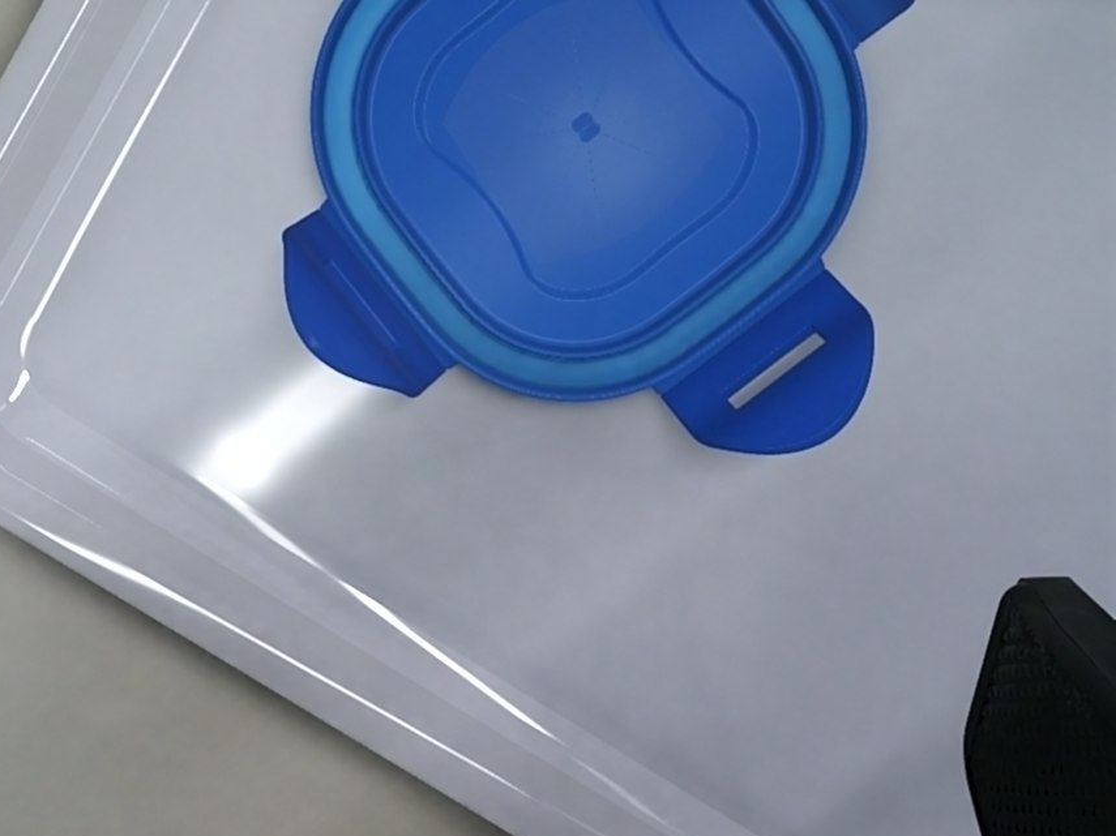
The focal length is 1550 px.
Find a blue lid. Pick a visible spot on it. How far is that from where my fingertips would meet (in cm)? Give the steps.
Where the fingertips would meet: pixel (453, 660), depth ≈ 14.7 cm
Blue lid: pixel (648, 148), depth ≈ 25.0 cm
Ahead = object depth - fingertip depth = 25.0 - 14.7 = 10.3 cm
Right of the fingertips ≈ 3.2 cm
Down from the fingertips ≈ -7.2 cm
Straight-line distance = √(ahead² + right² + down²) = √(10.3² + 3.2² + (-7.2)²) = 13.0 cm
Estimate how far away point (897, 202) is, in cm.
25.4
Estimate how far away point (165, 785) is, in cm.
27.8
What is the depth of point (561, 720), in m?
0.270
